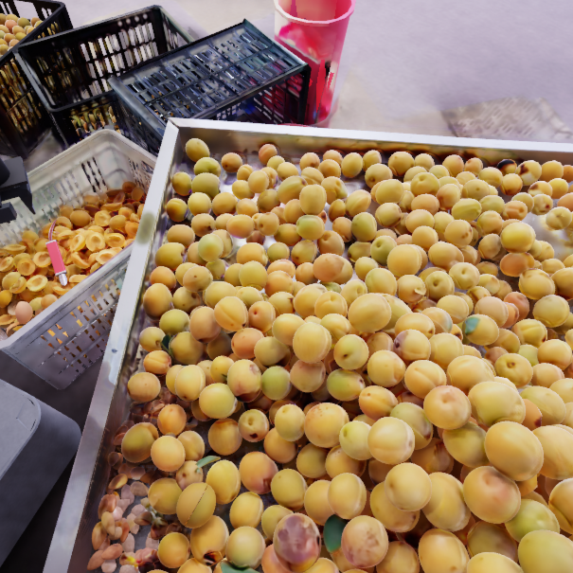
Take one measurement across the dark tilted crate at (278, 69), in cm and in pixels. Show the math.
Real size: about 52.6 cm
Edges: (115, 106), (307, 64)
Apparent size = sqrt((307 - 115)^2 + (106 - 64)^2) = 197 px
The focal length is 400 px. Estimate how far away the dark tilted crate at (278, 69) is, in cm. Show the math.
Depth = focal length * real size / apparent size = 400 * 52.6 / 197 = 106.8 cm
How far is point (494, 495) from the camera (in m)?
0.334
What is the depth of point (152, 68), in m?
1.060
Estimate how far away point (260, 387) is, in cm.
49.2
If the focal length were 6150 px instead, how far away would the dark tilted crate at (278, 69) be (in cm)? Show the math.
Depth = focal length * real size / apparent size = 6150 * 52.6 / 197 = 1642.1 cm
